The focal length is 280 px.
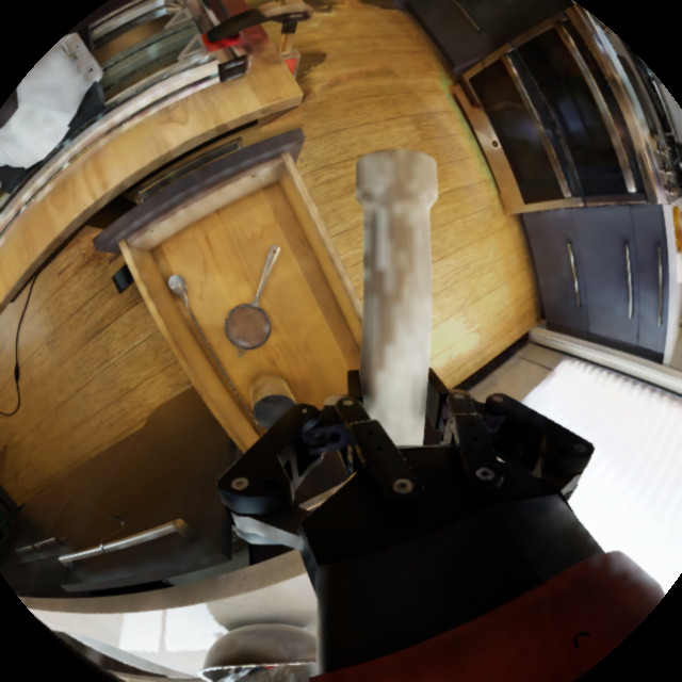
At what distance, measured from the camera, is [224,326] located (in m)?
0.43

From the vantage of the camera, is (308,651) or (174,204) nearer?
(308,651)

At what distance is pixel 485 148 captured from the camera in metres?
1.03

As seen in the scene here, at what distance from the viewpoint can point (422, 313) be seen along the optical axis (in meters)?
0.13

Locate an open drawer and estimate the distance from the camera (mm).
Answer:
(231, 222), 402 mm

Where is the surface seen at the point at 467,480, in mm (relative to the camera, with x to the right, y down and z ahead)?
(36, 40, 69)

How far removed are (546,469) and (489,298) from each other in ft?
4.76

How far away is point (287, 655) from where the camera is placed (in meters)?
0.16

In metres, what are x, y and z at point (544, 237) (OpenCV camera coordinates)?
(1.012, -0.518, 1.098)

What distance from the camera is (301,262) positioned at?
448 millimetres

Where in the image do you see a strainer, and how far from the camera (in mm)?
[255, 326], 436 mm

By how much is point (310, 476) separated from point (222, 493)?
33.3 cm

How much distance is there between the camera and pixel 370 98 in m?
0.93

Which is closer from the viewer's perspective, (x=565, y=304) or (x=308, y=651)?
(x=308, y=651)

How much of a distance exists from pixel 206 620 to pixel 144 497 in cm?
26.3

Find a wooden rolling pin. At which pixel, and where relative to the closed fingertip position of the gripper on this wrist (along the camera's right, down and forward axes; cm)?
(402,198), offset (-0.3, -8.8, -5.8)

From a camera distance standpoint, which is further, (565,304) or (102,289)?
(565,304)

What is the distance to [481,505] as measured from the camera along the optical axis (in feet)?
0.21

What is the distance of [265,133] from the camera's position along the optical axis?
869 mm
